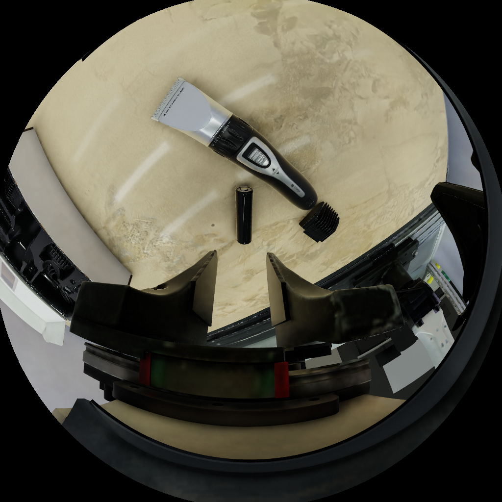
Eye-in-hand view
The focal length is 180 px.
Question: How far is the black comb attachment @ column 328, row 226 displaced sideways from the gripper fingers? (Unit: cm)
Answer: right by 11.2 cm

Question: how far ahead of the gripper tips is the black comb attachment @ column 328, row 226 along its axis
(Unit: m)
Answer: 0.065 m

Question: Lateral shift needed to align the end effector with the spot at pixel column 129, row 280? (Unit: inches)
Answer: left by 6.7 in

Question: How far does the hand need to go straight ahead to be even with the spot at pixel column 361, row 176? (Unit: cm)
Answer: 10.4 cm

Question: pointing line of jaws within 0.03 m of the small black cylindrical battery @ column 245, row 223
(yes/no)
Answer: yes

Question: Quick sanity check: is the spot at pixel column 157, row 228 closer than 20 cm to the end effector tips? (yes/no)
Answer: yes

